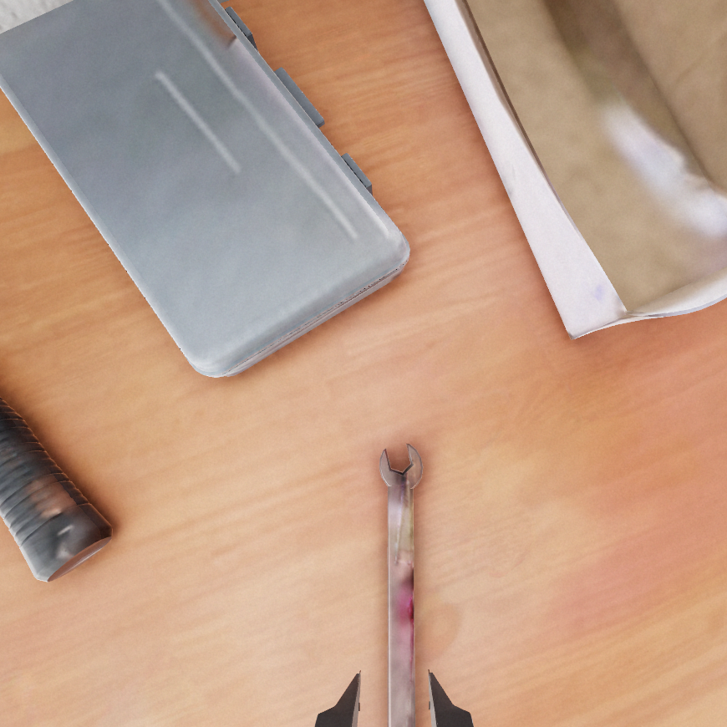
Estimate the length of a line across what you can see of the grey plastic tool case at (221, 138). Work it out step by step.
Actual span ≈ 13.5 cm
Edges: (95, 225), (298, 86)
Span in the image = √((298 − 95)² + (225 − 86)²) = 246 px
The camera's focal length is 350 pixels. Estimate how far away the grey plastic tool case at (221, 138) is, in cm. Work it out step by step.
Depth = focal length × actual span / span in the image = 350 × 13.5 / 246 = 19.2 cm
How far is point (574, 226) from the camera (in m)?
0.153
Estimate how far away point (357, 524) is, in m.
0.195
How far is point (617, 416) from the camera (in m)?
0.203
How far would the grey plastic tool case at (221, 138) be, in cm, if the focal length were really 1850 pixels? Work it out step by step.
Depth = focal length × actual span / span in the image = 1850 × 13.5 / 246 = 101.5 cm
